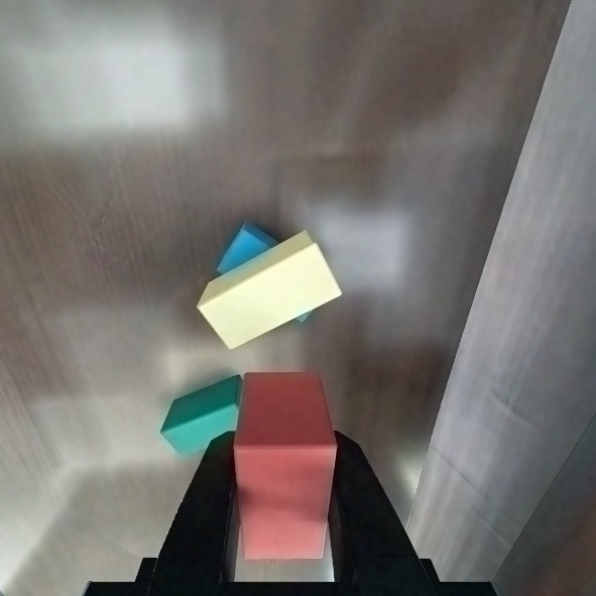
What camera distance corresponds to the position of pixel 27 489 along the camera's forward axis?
0.761 ft

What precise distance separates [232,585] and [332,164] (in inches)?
6.62

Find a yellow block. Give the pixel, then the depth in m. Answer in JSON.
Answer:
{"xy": [302, 271], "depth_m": 0.111}

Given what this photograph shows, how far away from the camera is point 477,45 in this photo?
0.413 ft

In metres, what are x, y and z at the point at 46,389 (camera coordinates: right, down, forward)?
(-0.195, 0.069, 0.186)

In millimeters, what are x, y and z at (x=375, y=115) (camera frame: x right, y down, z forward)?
(41, -101, 133)

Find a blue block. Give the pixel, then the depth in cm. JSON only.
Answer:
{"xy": [234, 258], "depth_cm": 13.1}

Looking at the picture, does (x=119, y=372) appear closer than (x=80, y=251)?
No

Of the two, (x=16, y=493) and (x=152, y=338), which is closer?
(x=152, y=338)

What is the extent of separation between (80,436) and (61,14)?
11.15 inches

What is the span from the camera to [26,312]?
156 mm

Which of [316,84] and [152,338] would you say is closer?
[316,84]

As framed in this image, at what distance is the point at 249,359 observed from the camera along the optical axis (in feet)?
0.643

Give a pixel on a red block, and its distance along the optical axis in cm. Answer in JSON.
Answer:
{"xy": [273, 434], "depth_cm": 7.7}

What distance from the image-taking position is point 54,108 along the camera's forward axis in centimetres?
11.0

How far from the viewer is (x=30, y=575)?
295mm

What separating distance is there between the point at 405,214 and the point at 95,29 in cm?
18.8

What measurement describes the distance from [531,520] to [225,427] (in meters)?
0.156

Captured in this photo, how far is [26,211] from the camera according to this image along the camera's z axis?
129 millimetres

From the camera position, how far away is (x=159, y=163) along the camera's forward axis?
128 mm
